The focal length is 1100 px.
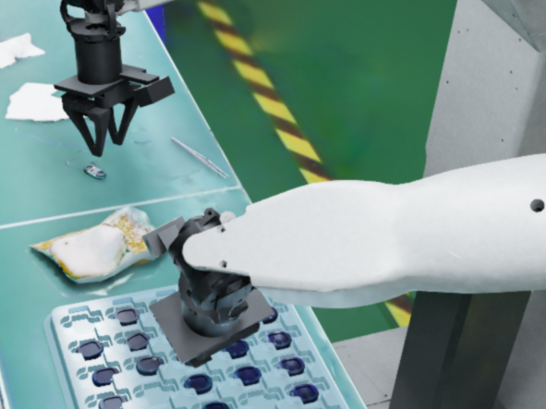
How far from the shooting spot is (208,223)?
0.93 meters

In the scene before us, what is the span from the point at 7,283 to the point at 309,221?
544mm

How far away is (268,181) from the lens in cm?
281.2

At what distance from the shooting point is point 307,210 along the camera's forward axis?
88.8cm

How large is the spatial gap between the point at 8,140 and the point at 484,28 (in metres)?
0.66

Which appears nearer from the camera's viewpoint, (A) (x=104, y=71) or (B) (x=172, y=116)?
(A) (x=104, y=71)

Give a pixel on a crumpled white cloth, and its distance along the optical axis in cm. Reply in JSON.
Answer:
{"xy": [7, 51], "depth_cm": 166.8}

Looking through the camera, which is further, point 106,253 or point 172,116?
point 172,116

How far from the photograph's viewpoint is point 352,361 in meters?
2.02

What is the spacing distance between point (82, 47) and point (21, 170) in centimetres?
23.1

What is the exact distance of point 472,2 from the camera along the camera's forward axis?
1.40 metres

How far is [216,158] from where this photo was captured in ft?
5.00

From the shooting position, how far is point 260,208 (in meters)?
0.90

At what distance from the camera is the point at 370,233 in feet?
2.86

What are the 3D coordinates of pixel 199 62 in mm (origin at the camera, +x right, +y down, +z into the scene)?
(-218, -419, 3222)

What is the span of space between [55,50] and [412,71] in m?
1.74

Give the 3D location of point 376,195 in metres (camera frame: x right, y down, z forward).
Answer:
(0.081, -0.007, 0.882)
